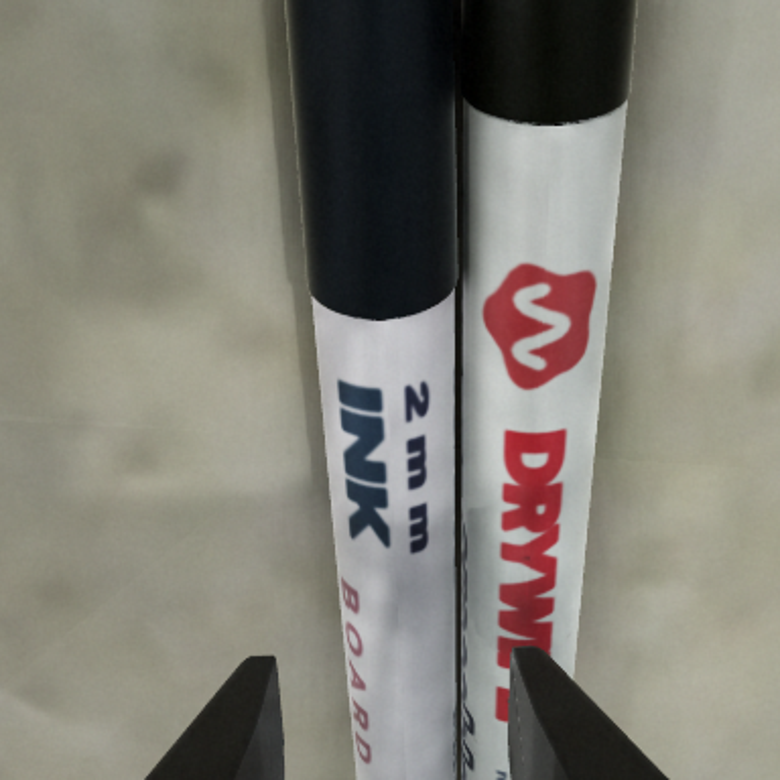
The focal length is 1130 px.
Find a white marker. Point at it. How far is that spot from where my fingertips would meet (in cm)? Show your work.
Where the fingertips would meet: pixel (394, 698), depth ≈ 11.6 cm
White marker: pixel (405, 443), depth ≈ 11.5 cm
Ahead = object depth - fingertip depth = 11.5 - 11.6 = -0.1 cm
Right of the fingertips ≈ 0.1 cm
Down from the fingertips ≈ -2.6 cm
Straight-line distance = √(ahead² + right² + down²) = √((-0.1)² + 0.1² + (-2.6)²) = 2.6 cm
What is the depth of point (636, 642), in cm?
15.6
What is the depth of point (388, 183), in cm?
9.7
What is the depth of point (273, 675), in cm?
10.8
